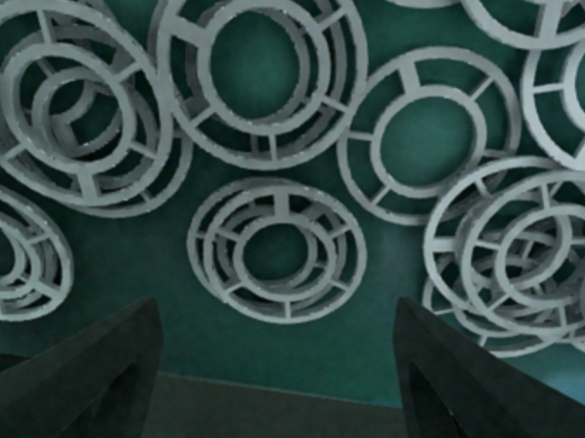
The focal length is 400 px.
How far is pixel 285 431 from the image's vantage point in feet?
4.331

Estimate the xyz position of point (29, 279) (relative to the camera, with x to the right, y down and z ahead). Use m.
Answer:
(-0.087, 0.020, 0.134)

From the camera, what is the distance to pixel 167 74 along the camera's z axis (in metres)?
0.100

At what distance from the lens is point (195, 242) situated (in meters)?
0.132

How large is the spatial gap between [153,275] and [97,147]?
49 millimetres

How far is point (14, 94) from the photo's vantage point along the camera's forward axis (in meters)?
0.104

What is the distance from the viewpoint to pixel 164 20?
9.5 cm

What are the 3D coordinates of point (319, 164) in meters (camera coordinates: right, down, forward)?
(0.008, -0.017, 0.124)

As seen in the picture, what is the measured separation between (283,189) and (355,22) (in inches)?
1.87

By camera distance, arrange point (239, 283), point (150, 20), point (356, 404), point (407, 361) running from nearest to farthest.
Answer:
point (407, 361) < point (150, 20) < point (239, 283) < point (356, 404)

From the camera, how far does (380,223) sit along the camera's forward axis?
0.132 meters

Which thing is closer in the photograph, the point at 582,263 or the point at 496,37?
the point at 496,37

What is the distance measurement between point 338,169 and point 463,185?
3.7cm

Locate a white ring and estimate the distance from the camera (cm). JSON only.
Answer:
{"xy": [279, 192], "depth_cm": 11.8}

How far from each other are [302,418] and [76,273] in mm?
1311

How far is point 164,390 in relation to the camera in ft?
4.062

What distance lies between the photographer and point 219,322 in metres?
0.153

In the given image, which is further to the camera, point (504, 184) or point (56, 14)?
point (504, 184)
